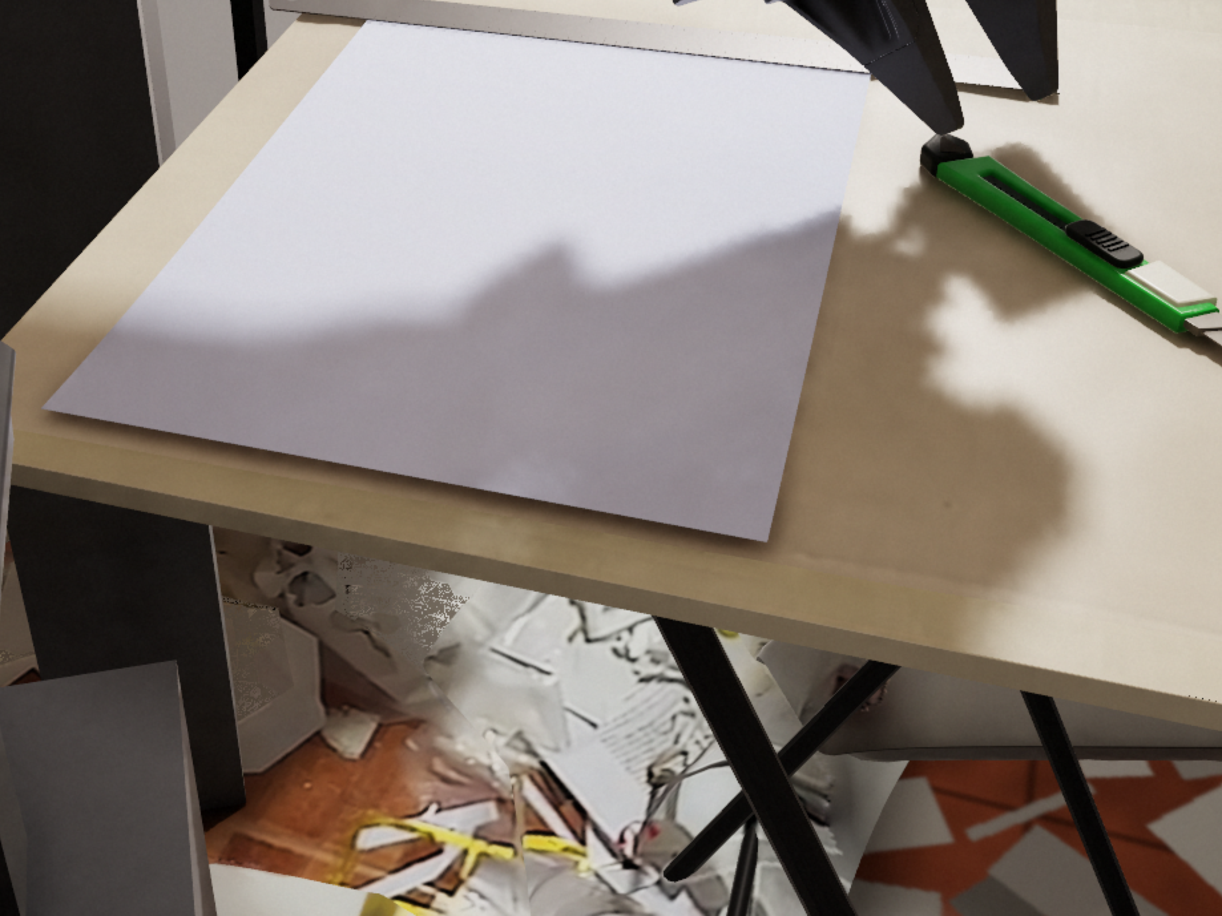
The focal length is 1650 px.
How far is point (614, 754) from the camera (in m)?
1.38
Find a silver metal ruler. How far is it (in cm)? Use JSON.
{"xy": [724, 48], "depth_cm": 68.7}
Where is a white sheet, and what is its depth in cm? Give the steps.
Location: (396, 289)
Opposite edges: (220, 198), (818, 308)
Apparent size = √((818 − 220)² + (308 − 198)²) = 608 px
Real size ≈ 21.4 cm
Distance from the camera = focal length × real size ÷ apparent size = 1650 × 21.4 ÷ 608 = 58.1 cm
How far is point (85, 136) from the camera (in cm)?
102.3
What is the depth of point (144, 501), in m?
0.47
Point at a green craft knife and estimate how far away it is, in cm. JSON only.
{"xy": [1157, 295], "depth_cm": 52.3}
